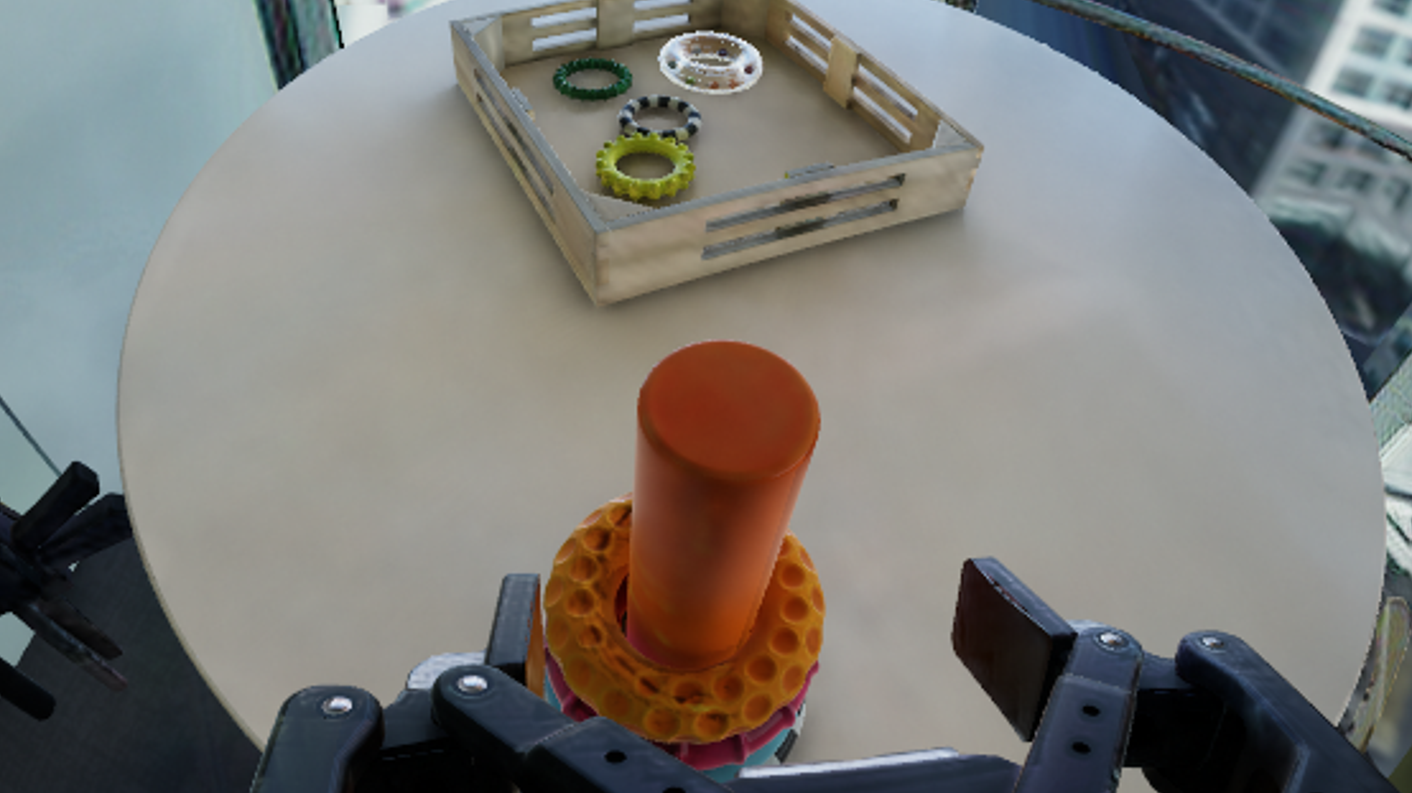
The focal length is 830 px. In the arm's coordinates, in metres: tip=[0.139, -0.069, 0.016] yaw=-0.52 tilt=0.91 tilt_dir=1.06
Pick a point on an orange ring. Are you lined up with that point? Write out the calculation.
Orange ring: at (584, 552)
Where the gripper would land, going straight down: (712, 691)
Error right in the image ≈ -0.035 m
Error up in the image ≈ 0.048 m
Image right, in the arm's axes = (cos(yaw), sin(yaw)) = (cos(-0.52), sin(-0.52)) = (0.868, -0.497)
Image up, in the arm's axes = (-sin(yaw), cos(yaw)) = (0.497, 0.868)
Move = error right × image right + error up × image up = -0.035 × (0.868, -0.497) + 0.048 × (0.497, 0.868) = (-0.007, 0.059) m
New position = tip + move = (0.139, -0.069) + (-0.007, 0.059) = (0.132, -0.010) m
Distance to move = √((-0.007)² + 0.059²) = 0.059 m
Lined up (within 0.02 m)? 0.059 ≥ 0.02, so no
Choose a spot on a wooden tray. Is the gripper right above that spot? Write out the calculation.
Wooden tray: at (750, 182)
Where the gripper would land, going straight down: (712, 691)
Error right in the image ≈ 0.074 m
Error up in the image ≈ 0.376 m
Image right, in the arm's axes = (cos(yaw), sin(yaw)) = (cos(-0.52), sin(-0.52)) = (0.868, -0.497)
Image up, in the arm's axes = (-sin(yaw), cos(yaw)) = (0.497, 0.868)
Move = error right × image right + error up × image up = 0.074 × (0.868, -0.497) + 0.376 × (0.497, 0.868) = (0.251, 0.290) m
New position = tip + move = (0.139, -0.069) + (0.251, 0.290) = (0.390, 0.221) m
Distance to move = √(0.251² + 0.290²) = 0.384 m
Lined up (within 0.02 m)? 0.384 ≥ 0.02, so no
